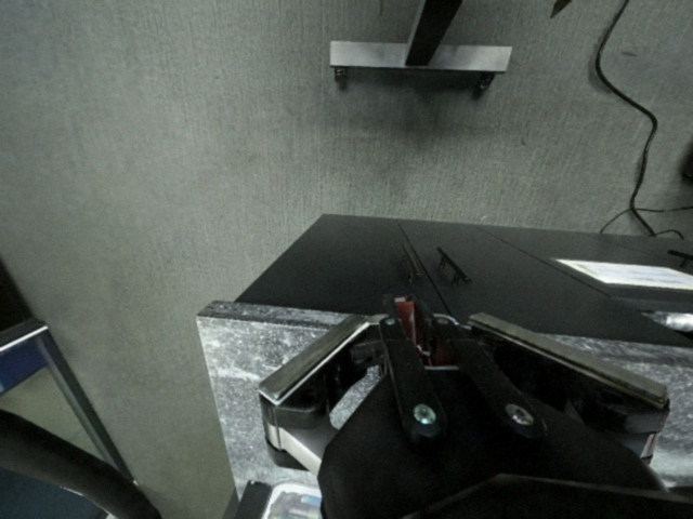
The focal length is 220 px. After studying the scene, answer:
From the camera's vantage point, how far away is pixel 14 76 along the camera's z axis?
0.969 m

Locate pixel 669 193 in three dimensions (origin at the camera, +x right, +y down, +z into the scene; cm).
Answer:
(133.3, -27.5, 91.3)

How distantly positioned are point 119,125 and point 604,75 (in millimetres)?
1972

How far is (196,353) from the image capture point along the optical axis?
1503mm

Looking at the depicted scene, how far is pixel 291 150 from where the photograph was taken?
38.65 inches

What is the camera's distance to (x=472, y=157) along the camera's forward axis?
3.047ft

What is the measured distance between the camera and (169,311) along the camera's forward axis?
4.559ft

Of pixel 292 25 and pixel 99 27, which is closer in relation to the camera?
pixel 292 25

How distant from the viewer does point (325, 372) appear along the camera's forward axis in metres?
0.090

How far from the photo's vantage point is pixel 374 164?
97.3cm

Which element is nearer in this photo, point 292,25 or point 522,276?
point 522,276

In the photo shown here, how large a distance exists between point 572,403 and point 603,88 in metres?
1.319

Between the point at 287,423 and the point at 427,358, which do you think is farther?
the point at 427,358

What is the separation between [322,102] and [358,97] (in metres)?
0.150

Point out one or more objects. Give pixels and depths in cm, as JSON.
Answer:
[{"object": "cabinet door", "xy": [642, 292], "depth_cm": 41.5}, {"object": "black power cord", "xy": [622, 95], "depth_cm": 80.5}]

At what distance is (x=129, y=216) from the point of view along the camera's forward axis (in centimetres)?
117.1

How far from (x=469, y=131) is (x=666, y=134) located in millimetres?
725

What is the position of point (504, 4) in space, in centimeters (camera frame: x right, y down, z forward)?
(53.6, -86.7, 75.3)
